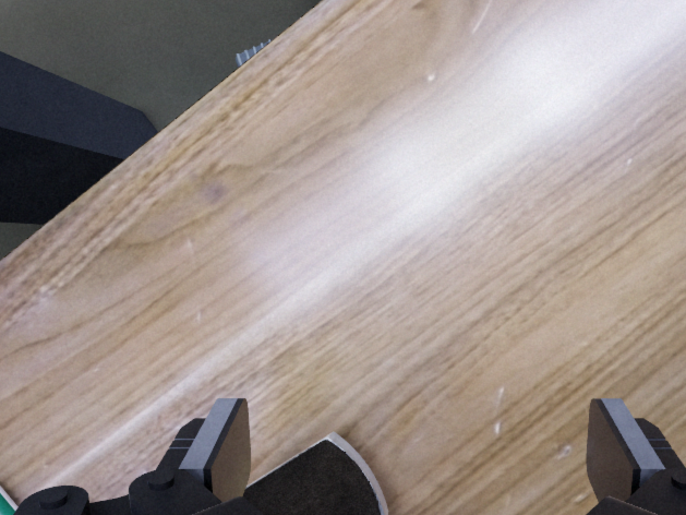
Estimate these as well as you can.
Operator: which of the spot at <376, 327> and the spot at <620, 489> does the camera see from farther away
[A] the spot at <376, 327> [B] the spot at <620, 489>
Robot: [A]
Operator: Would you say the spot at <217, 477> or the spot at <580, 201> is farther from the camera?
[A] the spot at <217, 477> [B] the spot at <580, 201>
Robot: [B]
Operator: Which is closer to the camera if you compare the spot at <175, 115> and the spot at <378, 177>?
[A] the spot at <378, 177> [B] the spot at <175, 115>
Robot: [A]
